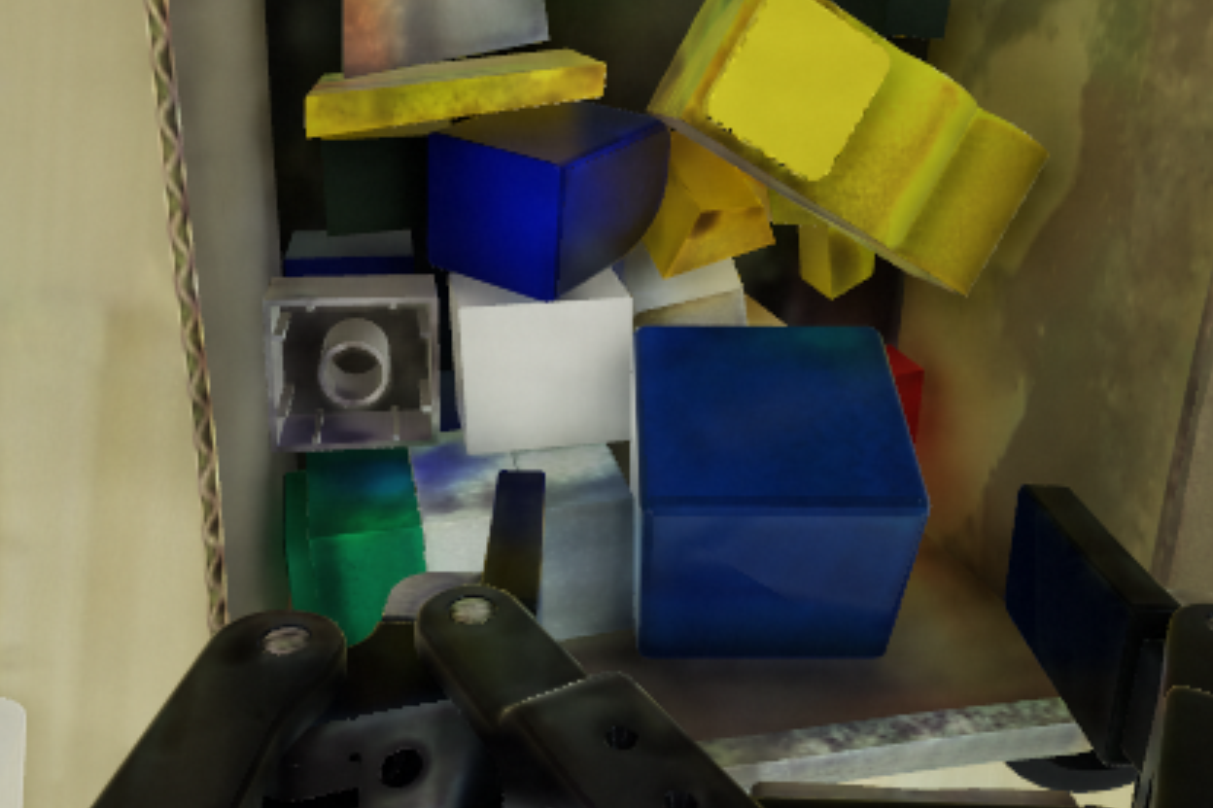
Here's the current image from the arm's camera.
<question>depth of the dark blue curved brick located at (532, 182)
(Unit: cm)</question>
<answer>~19.8 cm</answer>
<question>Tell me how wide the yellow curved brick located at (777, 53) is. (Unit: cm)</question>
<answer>~3.6 cm</answer>
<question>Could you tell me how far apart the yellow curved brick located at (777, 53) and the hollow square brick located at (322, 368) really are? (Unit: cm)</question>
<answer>~10.2 cm</answer>
